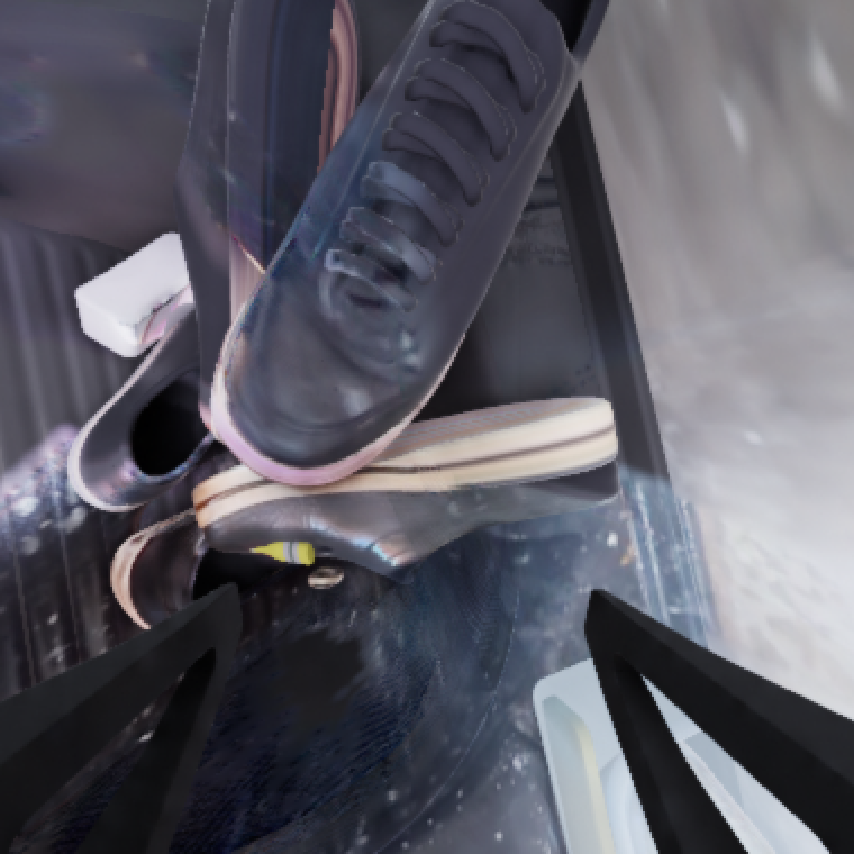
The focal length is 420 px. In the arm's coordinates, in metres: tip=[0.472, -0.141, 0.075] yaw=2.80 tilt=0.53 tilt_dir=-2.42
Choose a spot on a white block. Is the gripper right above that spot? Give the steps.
White block: at (156, 302)
Where the gripper would land: (351, 538)
Offset right in the image ≈ -0.127 m
Offset up in the image ≈ 0.151 m
Image right, in the arm's axes = (cos(yaw), sin(yaw)) = (cos(2.80), sin(2.80)) = (-0.942, 0.335)
Image up, in the arm's axes = (-sin(yaw), cos(yaw)) = (-0.335, -0.942)
Move = offset right * image right + offset up * image up = -0.127 * (-0.942, 0.335) + 0.151 * (-0.335, -0.942) = (0.069, -0.185) m
Target = tip + move = (0.472, -0.141) + (0.069, -0.185) = (0.541, -0.326) m
Length of the move = sqrt(0.069^2 + (-0.185)^2) = 0.197 m
Lined up (within 0.02 m)? 0.197 >= 0.02, so no
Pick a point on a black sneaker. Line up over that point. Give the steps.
Black sneaker: at (423, 187)
Where the gripper would land: (351, 538)
Offset right in the image ≈ 0.009 m
Offset up in the image ≈ 0.133 m
Image right, in the arm's axes = (cos(yaw), sin(yaw)) = (cos(2.80), sin(2.80)) = (-0.942, 0.335)
Image up, in the arm's axes = (-sin(yaw), cos(yaw)) = (-0.335, -0.942)
Move = offset right * image right + offset up * image up = 0.009 * (-0.942, 0.335) + 0.133 * (-0.335, -0.942) = (-0.053, -0.122) m
Target = tip + move = (0.472, -0.141) + (-0.053, -0.122) = (0.419, -0.263) m
Length of the move = sqrt((-0.053)^2 + (-0.122)^2) = 0.133 m
Lined up to begin with (within 0.02 m)? 0.133 >= 0.02, so no
